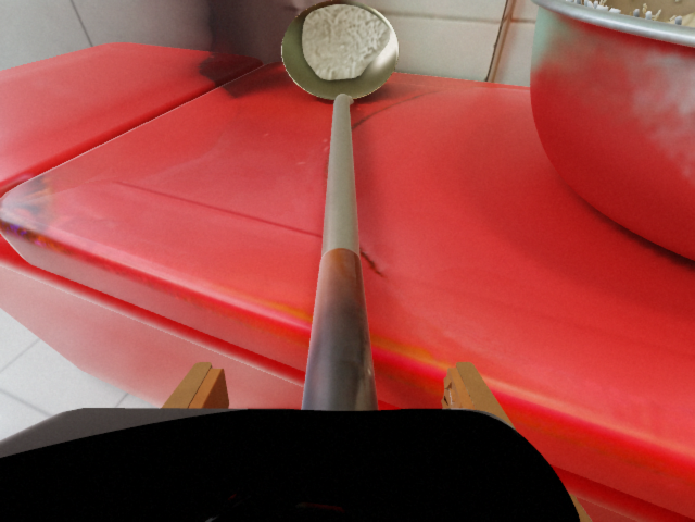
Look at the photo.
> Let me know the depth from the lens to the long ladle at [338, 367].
The z-distance from the camera to the long ladle at [338, 367] is 132 mm.
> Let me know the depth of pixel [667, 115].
The z-distance from the camera to pixel [667, 115] is 152 mm.
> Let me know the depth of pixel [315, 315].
The z-distance from the camera to pixel [315, 315] is 159 mm.
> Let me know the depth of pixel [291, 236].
The z-distance from the camera to pixel [291, 236] is 236 mm.
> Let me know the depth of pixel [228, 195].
The z-distance from the camera to pixel [228, 195] is 273 mm.
